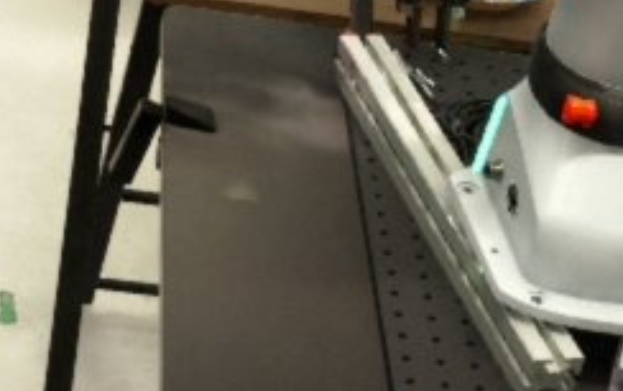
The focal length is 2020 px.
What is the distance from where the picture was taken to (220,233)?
1547 mm

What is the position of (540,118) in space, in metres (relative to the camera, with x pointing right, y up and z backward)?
(0.165, 0.055, -1.473)

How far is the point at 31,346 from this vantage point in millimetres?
2504

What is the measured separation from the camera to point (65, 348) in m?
2.198

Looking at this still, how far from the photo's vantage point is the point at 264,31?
181.6 cm

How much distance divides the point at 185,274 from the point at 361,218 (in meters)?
0.176

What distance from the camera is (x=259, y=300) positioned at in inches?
58.61

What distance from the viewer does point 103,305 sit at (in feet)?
8.532

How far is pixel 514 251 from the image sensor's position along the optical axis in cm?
147.7

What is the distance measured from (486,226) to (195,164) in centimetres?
25.4

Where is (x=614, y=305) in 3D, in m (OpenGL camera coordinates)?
(0.216, -0.078, -1.453)

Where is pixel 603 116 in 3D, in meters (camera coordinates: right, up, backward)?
(0.205, 0.056, -1.433)

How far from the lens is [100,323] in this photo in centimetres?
256.9

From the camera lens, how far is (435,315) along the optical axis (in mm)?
1498
